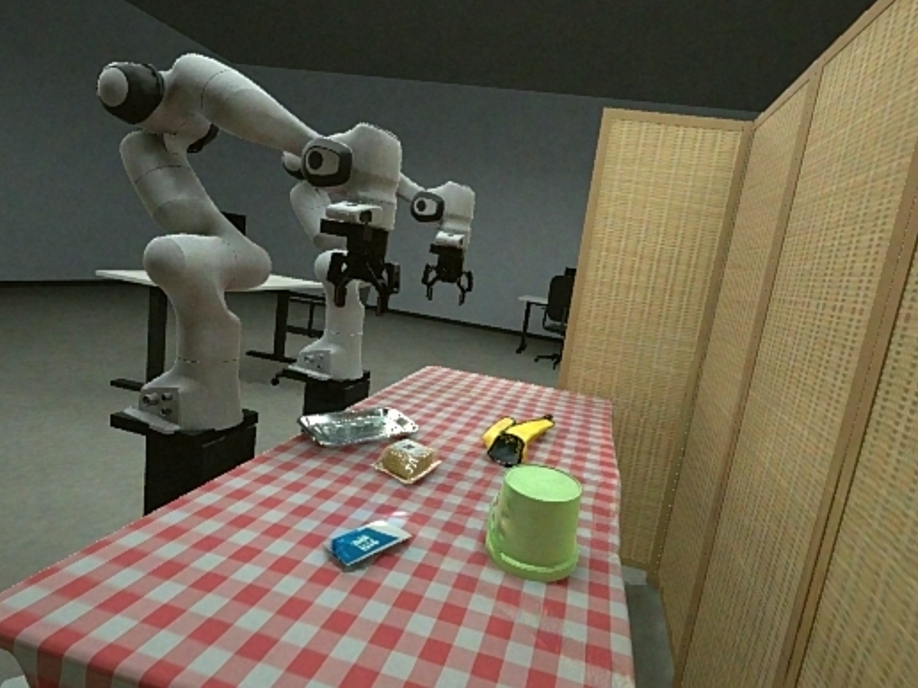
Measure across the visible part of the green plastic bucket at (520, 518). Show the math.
Actual size ≈ 15.7 cm
Opposite edges: (527, 565), (539, 464)
Size in pixels = √((539 - 527)² + (565 - 464)²) = 102 px
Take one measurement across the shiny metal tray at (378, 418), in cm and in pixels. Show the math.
Actual size ≈ 25.1 cm
Opposite edges: (306, 432), (410, 420)
Size in pixels = √((410 - 306)² + (432 - 420)²) = 105 px
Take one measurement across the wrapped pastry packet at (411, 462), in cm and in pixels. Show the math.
Actual size ≈ 10.1 cm
Opposite edges: (384, 448), (429, 471)
Size in pixels = √((429 - 384)² + (471 - 448)²) = 51 px
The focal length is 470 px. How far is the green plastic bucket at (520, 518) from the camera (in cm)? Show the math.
Depth = focal length × actual size / size in pixels = 470 × 15.7 / 102 = 72.3 cm
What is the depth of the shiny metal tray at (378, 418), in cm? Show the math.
Depth = focal length × actual size / size in pixels = 470 × 25.1 / 105 = 112.4 cm
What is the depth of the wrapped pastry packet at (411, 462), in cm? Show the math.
Depth = focal length × actual size / size in pixels = 470 × 10.1 / 51 = 93.1 cm
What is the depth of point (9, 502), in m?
1.77
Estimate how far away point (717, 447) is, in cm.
136.6
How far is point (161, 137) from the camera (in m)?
0.93
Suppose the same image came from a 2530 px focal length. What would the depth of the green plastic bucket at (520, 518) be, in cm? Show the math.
Depth = focal length × actual size / size in pixels = 2530 × 15.7 / 102 = 389.4 cm
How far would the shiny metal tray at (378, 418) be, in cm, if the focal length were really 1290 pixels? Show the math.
Depth = focal length × actual size / size in pixels = 1290 × 25.1 / 105 = 308.4 cm
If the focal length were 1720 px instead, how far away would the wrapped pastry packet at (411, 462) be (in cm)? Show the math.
Depth = focal length × actual size / size in pixels = 1720 × 10.1 / 51 = 340.6 cm
